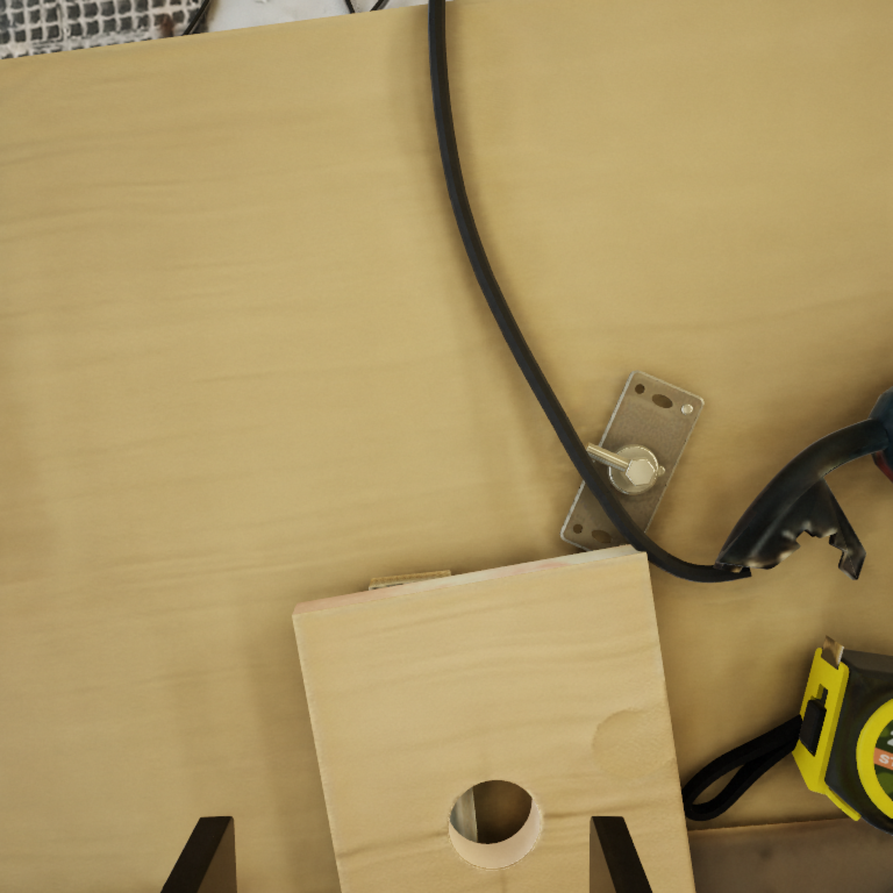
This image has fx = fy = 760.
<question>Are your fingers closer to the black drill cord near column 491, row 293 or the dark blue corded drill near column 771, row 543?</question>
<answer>The dark blue corded drill</answer>
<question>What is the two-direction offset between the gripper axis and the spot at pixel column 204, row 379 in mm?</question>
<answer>Left 98 mm; up 94 mm</answer>
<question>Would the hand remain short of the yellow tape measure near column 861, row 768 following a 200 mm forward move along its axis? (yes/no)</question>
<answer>No</answer>
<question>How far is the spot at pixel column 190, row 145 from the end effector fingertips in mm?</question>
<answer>283 mm</answer>
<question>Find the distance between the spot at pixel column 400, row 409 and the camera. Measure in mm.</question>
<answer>329 mm</answer>
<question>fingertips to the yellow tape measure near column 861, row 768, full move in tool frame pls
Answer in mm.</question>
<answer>Right 166 mm; down 52 mm; forward 113 mm</answer>
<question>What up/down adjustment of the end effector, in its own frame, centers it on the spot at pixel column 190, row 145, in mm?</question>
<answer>Up 194 mm</answer>
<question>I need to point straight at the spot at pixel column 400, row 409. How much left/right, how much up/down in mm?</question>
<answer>Left 13 mm; up 81 mm</answer>
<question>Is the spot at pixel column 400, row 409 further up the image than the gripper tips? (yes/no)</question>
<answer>Yes</answer>
